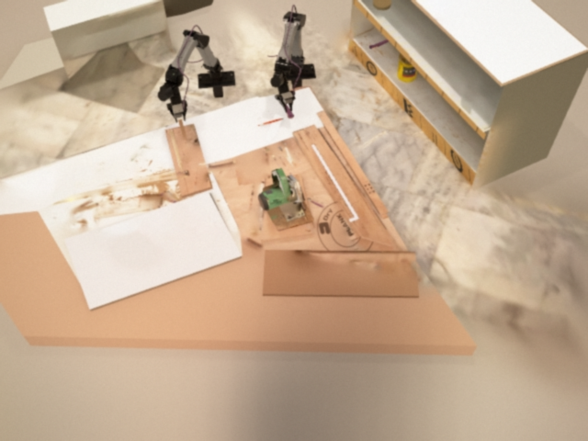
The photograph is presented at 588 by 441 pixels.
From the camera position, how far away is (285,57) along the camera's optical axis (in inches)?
141.86

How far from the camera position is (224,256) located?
3.309 meters

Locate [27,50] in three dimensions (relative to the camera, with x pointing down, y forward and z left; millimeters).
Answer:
(-1046, 4282, 1638)

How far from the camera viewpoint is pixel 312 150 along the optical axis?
144.33 inches

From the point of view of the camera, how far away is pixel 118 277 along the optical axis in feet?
10.679

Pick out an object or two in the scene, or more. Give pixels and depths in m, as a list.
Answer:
- white panel [158, 240]: 3.365 m
- narrow wooden strip [365, 185]: 3.551 m
- wooden plank [377, 234]: 3.370 m
- green electric saw [279, 195]: 3.365 m

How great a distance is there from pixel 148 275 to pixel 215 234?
37.3 centimetres

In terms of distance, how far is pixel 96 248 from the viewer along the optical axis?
10.969 ft

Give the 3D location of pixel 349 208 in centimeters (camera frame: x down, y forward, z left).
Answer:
(-6.1, 345.6, -27.5)

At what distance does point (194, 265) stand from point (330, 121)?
1.125m

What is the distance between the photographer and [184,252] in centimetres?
332.6

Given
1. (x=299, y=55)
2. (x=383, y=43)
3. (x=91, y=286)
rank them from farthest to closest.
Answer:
(x=383, y=43) > (x=299, y=55) > (x=91, y=286)

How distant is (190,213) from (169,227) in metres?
0.126

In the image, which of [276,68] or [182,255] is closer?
[182,255]

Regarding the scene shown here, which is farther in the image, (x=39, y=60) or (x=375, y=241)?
(x=39, y=60)

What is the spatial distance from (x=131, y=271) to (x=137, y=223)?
10.59 inches

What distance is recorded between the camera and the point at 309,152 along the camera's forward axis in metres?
3.659

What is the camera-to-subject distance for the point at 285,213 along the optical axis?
11.251 ft
